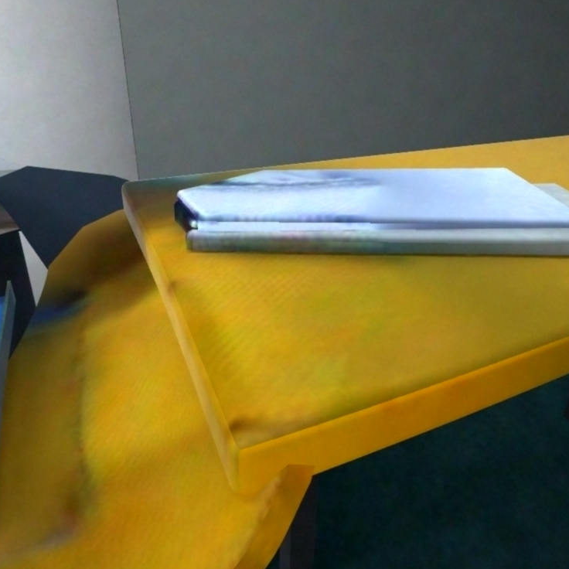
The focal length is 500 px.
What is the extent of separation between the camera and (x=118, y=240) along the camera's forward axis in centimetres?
69.3

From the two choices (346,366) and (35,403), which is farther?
(35,403)

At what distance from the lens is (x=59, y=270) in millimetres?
663

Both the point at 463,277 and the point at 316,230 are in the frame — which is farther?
the point at 316,230

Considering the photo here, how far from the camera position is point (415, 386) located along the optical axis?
34.0 cm

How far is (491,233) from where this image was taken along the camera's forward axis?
0.510 m

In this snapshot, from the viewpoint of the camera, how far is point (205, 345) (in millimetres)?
376

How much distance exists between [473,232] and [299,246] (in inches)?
7.15

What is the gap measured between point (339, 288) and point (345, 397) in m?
0.139

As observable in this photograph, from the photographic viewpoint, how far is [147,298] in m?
0.573

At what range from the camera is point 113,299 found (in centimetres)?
59.2

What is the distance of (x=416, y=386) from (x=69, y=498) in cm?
24.3

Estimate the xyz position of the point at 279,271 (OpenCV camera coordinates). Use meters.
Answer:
(-0.004, -0.013, 0.475)

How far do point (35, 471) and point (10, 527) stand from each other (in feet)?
0.140

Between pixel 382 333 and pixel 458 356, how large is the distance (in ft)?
0.192

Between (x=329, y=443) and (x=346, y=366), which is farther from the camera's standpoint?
(x=346, y=366)

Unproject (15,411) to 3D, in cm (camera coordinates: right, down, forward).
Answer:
(-22.1, 10.4, 43.1)

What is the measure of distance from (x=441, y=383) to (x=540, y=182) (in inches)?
20.20

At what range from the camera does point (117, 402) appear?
421 millimetres

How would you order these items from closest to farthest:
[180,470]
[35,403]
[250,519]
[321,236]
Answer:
[250,519] → [180,470] → [35,403] → [321,236]

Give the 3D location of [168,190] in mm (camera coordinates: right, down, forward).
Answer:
(-155, -126, 669)

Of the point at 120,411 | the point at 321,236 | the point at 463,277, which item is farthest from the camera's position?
the point at 321,236

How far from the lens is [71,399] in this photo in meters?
0.436
